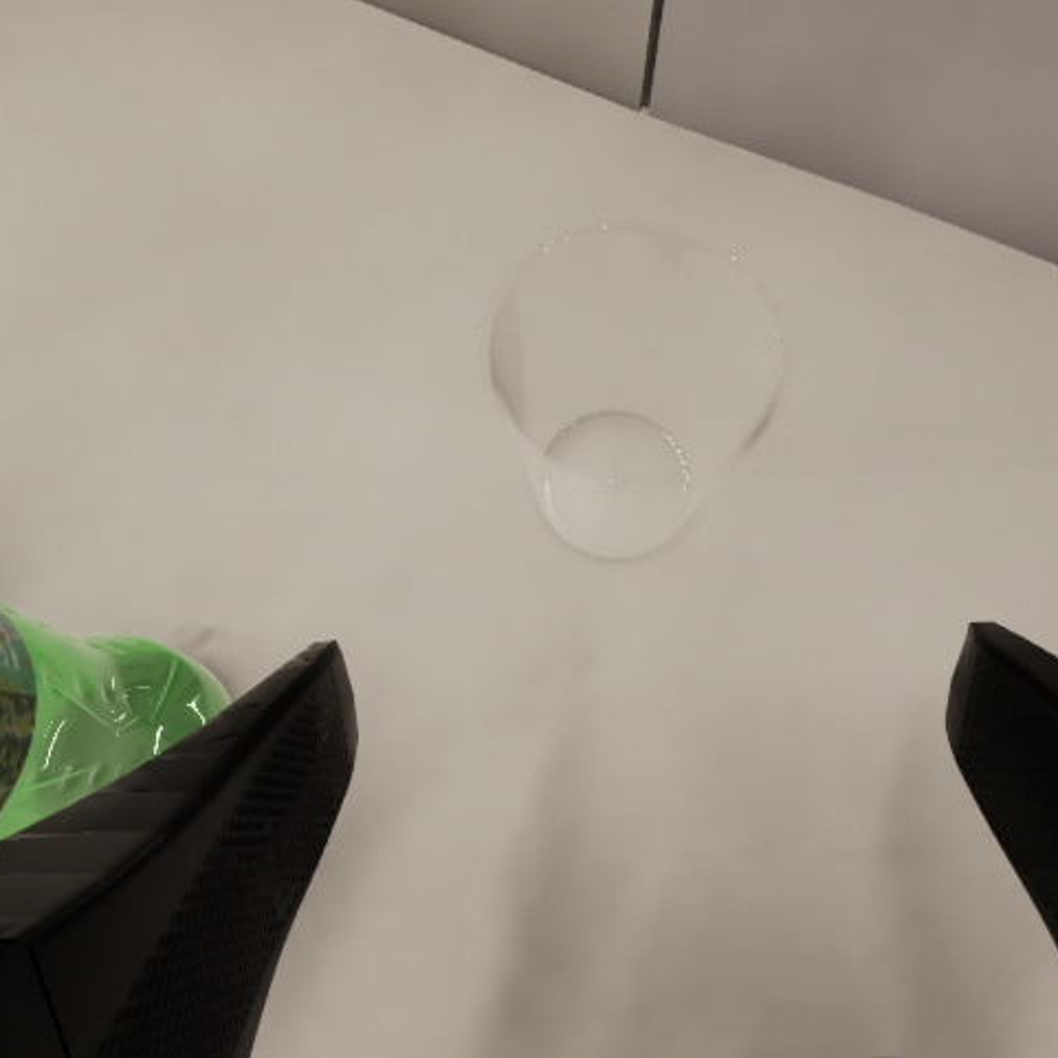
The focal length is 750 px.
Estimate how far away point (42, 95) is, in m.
0.310
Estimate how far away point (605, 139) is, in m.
0.323
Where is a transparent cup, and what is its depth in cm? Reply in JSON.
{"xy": [619, 430], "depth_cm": 27.3}
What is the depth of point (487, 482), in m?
0.264
